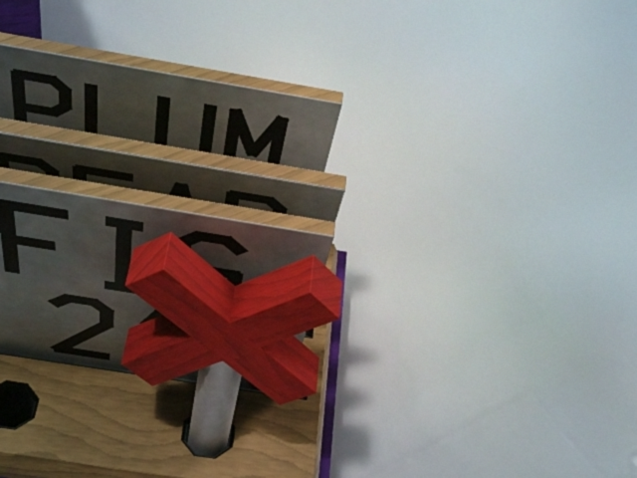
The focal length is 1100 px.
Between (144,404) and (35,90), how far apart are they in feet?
0.329

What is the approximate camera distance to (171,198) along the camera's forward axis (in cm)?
28.3

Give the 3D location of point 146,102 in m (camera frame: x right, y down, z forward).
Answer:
(-0.050, -0.039, 0.318)

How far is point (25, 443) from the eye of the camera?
1.068ft

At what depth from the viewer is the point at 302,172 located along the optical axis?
295mm

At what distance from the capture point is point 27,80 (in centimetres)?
31.5

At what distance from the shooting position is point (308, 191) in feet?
0.973

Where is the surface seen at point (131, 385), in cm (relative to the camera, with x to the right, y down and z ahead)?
(-5.8, 4.6, 34.2)

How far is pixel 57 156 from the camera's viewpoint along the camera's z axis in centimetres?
29.4

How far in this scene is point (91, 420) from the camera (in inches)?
13.12

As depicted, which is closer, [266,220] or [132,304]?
[266,220]

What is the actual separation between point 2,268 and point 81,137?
4.7 cm

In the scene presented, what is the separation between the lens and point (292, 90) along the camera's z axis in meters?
0.313

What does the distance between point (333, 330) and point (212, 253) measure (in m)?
0.097

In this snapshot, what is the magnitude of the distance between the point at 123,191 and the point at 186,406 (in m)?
0.088

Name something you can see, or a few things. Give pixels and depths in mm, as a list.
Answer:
- cross (220, 332): 285 mm

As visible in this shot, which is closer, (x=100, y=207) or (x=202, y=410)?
(x=100, y=207)
